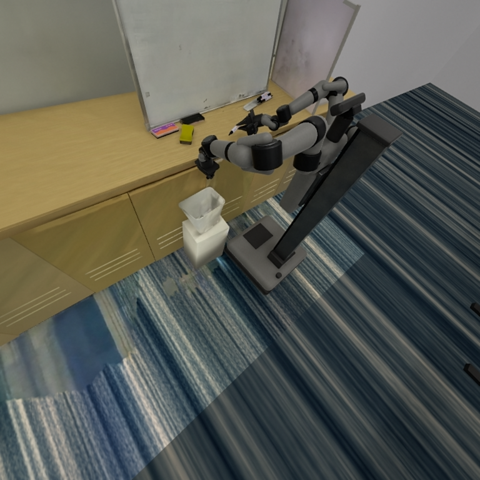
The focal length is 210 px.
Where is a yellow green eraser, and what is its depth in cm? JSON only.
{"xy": [185, 136], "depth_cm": 105.6}
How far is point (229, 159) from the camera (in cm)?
66.0
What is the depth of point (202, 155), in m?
0.834
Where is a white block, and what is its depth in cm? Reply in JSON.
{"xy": [198, 255], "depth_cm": 144.3}
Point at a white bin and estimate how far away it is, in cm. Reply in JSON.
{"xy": [200, 202], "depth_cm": 129.5}
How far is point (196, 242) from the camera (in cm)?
129.2
